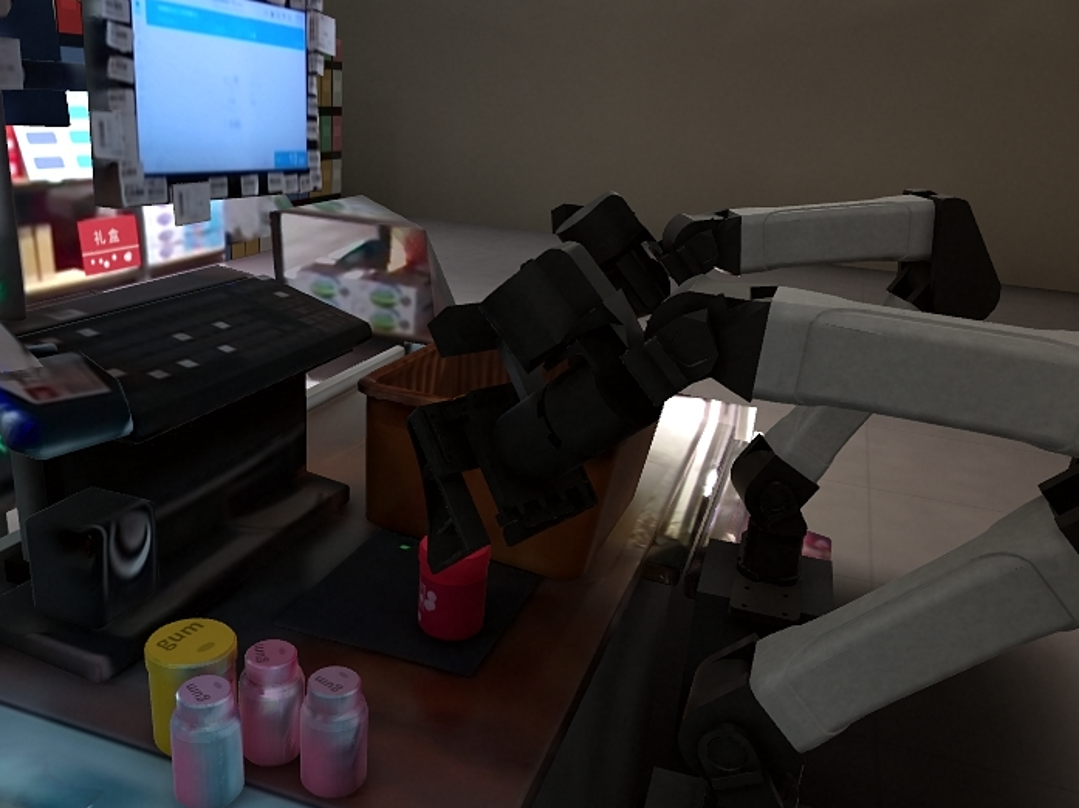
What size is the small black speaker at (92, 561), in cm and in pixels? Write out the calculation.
Real size ~ 13.1 cm
Edges: (88, 487), (97, 629)
Size in pixels = sqrt((97 - 88)**2 + (629 - 487)**2) = 142 px
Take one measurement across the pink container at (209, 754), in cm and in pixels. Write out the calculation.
Real size ~ 4.7 cm
Edges: (172, 758), (242, 754)
Size in pixels = sqrt((242 - 172)**2 + (758 - 754)**2) = 70 px
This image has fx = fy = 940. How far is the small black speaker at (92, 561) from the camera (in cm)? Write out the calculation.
Distance from the camera = focal length * real size / size in pixels = 940 * 13.1 / 142 = 86.7 cm
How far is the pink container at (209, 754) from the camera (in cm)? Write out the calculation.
Distance from the camera = focal length * real size / size in pixels = 940 * 4.7 / 70 = 63.1 cm
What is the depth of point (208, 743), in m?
0.634
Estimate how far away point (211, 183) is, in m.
0.967
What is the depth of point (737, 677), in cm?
59.0
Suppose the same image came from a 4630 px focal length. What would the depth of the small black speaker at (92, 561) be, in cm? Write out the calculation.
Distance from the camera = focal length * real size / size in pixels = 4630 * 13.1 / 142 = 427.1 cm
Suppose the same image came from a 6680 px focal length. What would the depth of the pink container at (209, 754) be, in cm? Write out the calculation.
Distance from the camera = focal length * real size / size in pixels = 6680 * 4.7 / 70 = 448.5 cm
